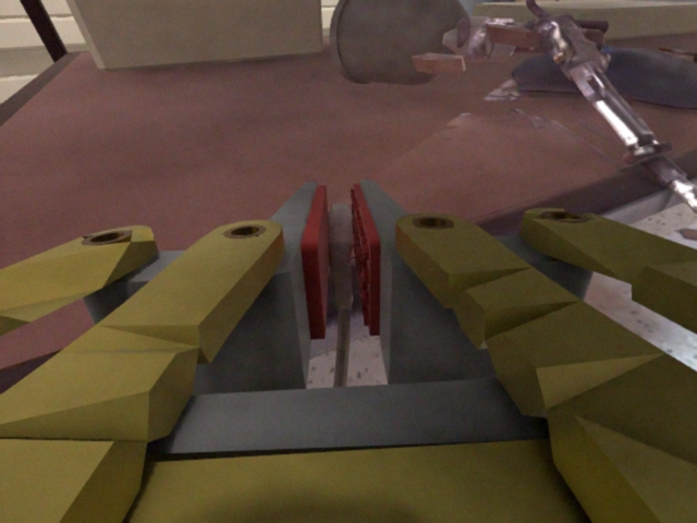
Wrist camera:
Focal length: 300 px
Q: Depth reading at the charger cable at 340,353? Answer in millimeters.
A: Approx. 84 mm.
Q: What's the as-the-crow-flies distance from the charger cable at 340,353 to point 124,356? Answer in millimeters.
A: Approx. 67 mm.
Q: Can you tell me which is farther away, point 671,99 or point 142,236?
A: Point 671,99.
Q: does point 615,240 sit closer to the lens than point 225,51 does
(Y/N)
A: Y.
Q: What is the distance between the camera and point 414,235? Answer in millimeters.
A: Approx. 40 mm.
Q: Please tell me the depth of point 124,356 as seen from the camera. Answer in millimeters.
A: Approx. 21 mm.
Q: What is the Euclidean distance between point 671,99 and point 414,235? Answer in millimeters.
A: Approx. 507 mm.
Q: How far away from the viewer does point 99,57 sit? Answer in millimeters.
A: Approx. 474 mm.
